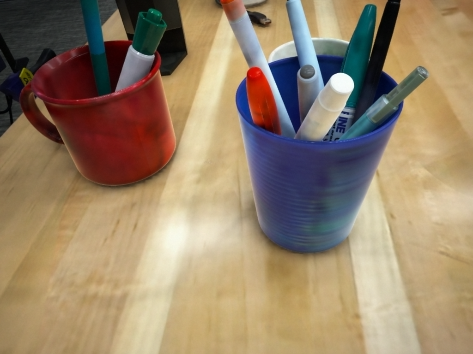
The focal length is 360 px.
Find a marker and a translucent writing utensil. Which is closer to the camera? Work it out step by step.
Marker: at (337, 90), depth ≈ 12.3 cm
Translucent writing utensil: at (357, 130), depth ≈ 17.3 cm
Depths: 12.3 < 17.3
Closer to the camera: marker
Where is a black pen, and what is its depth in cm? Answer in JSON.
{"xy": [379, 44], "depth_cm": 18.0}
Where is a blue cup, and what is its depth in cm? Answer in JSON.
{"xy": [295, 206], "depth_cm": 18.8}
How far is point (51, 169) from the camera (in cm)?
30.2
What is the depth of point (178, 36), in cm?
41.8
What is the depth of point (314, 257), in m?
0.222
